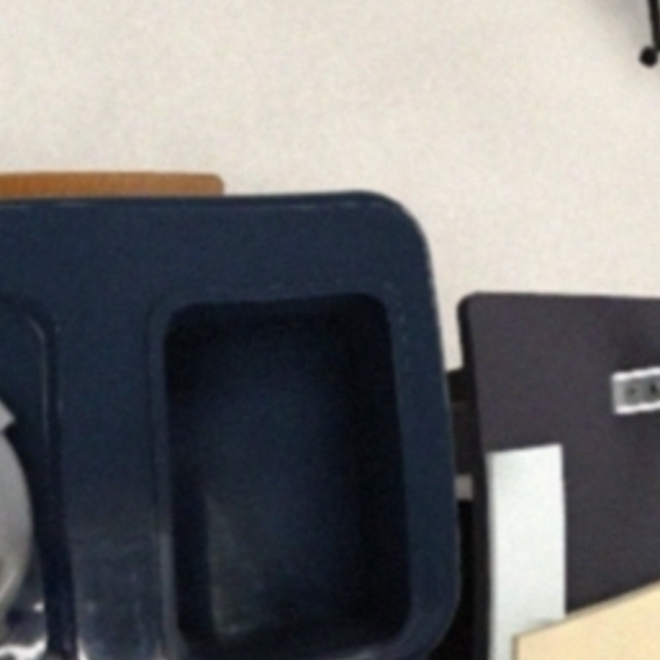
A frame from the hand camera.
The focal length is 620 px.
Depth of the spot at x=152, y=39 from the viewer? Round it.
98 cm
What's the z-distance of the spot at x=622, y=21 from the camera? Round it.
151 cm
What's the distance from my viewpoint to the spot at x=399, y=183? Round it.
109 cm
